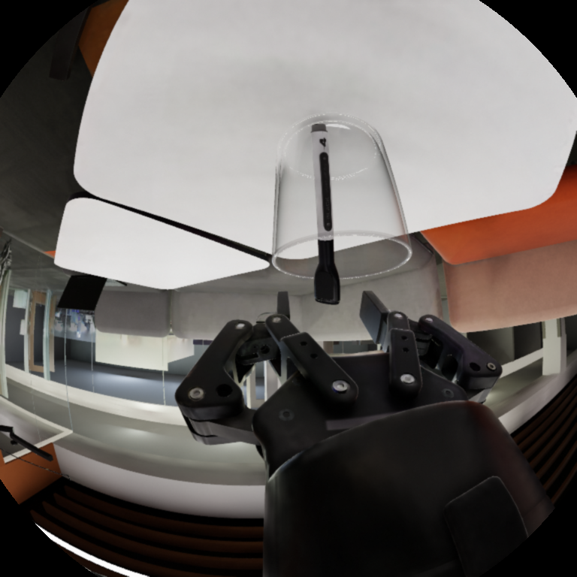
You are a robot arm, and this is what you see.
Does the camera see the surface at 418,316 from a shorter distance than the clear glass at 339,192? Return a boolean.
False
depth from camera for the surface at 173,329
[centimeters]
Approximately 156.9 centimeters.
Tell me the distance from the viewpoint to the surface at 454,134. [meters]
Approximately 0.116 meters.
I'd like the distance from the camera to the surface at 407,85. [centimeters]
Approximately 8.8 centimeters.
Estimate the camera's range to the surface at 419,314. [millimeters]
Approximately 1073 millimeters.
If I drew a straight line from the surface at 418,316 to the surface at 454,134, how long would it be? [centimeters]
Approximately 112.9 centimeters.
